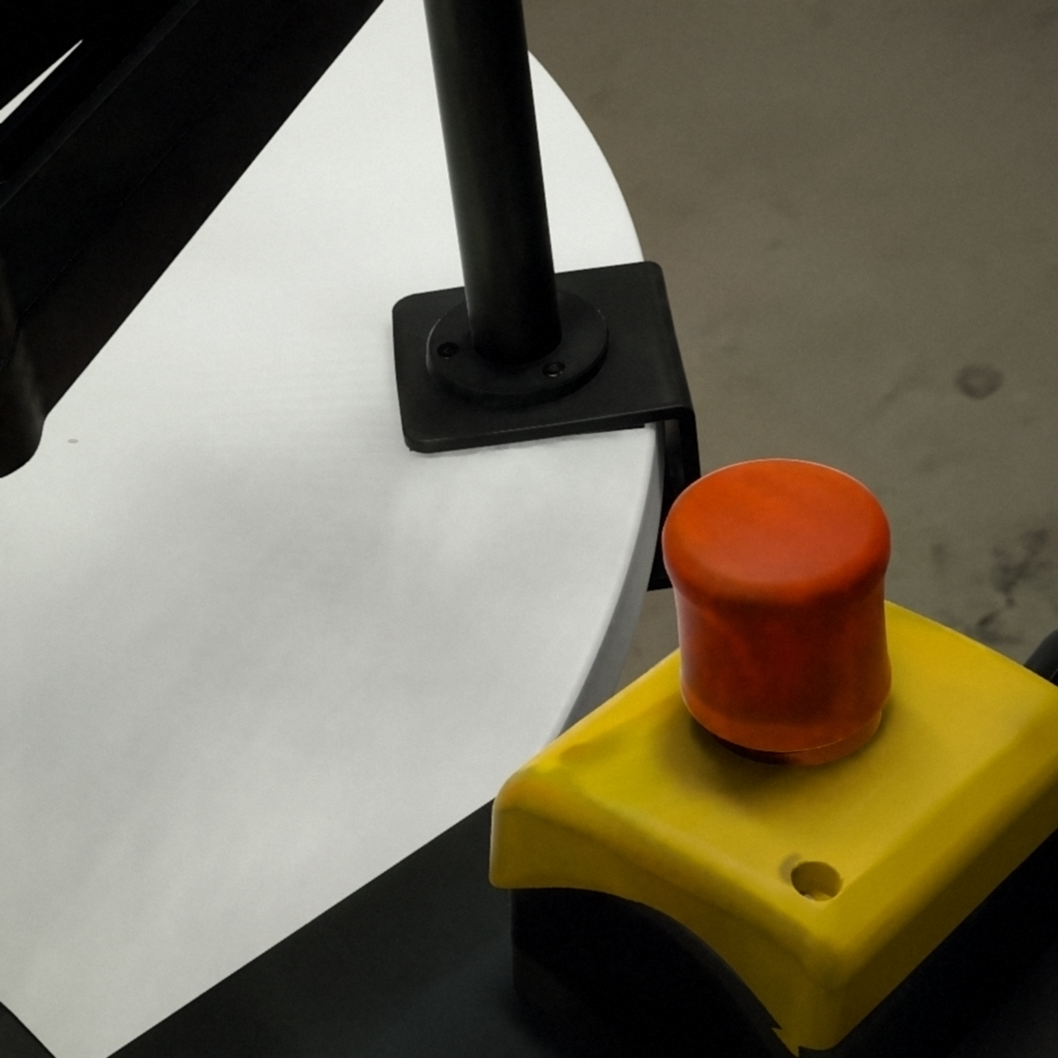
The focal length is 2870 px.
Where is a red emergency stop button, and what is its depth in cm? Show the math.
Position in the image: (761, 672)
Endpoints: (775, 458), (778, 752)
Size in pixels = √((778 - 775)² + (752 - 458)²) = 294 px
Physical size ≈ 4.9 cm
Depth = focal length · physical size / size in pixels = 2870 · 4.9 / 294 = 47.8 cm
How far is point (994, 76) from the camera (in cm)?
229.7
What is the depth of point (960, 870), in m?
0.481
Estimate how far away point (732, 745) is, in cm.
49.2
